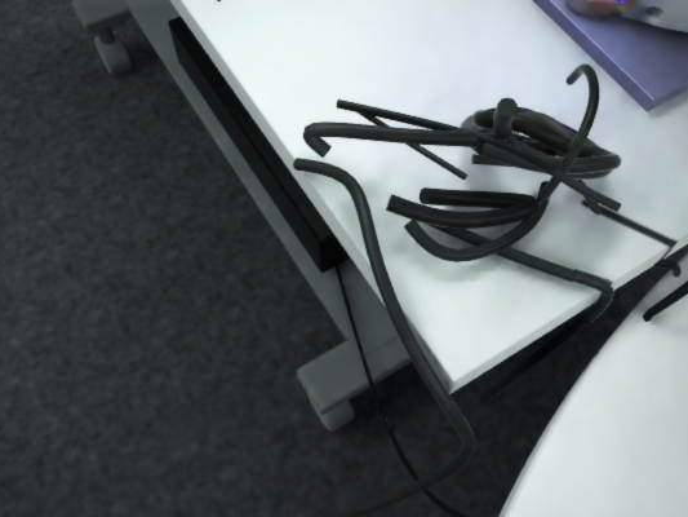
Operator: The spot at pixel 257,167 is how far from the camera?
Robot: 106.5 centimeters
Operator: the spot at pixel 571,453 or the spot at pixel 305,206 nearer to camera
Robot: The spot at pixel 571,453
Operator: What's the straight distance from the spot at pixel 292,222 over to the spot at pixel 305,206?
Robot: 6.7 centimeters
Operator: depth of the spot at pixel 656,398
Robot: 36.7 centimeters
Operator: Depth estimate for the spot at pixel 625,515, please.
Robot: 33.8 centimeters
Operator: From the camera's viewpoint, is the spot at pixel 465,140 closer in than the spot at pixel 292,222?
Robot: Yes
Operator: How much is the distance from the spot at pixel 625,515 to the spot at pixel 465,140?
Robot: 20.1 centimeters
